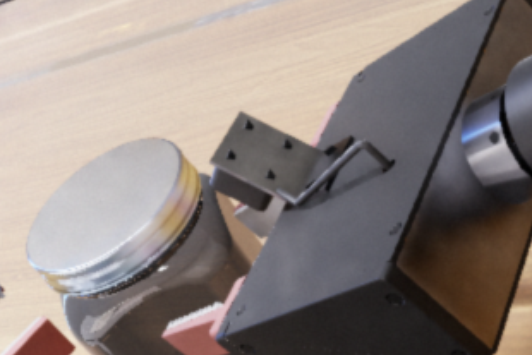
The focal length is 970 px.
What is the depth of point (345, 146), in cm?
34.5
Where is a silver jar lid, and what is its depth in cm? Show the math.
Position in the image: (138, 194)
Edge pixels: (42, 276), (185, 157)
Apparent size = √((185 − 42)² + (276 − 157)²) = 186 px
Physical size ≈ 7.9 cm
Depth = focal length × physical size / apparent size = 970 × 7.9 / 186 = 41.2 cm
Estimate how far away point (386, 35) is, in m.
0.677
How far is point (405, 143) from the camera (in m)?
0.308
